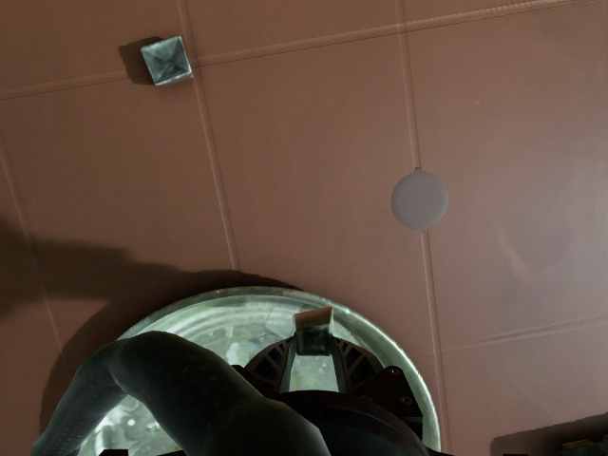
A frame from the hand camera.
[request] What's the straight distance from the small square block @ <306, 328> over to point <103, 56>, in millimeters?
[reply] Straight line: 230mm.
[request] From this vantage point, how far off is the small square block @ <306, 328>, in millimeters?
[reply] 197mm from the camera.
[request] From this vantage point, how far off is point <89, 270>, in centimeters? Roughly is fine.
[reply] I'd estimate 25cm.
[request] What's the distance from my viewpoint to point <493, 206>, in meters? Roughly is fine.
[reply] The camera is 0.26m from point <493, 206>.
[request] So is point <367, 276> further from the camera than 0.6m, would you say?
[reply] Nope.
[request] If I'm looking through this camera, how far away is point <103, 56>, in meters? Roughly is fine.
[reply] 0.23m or so.
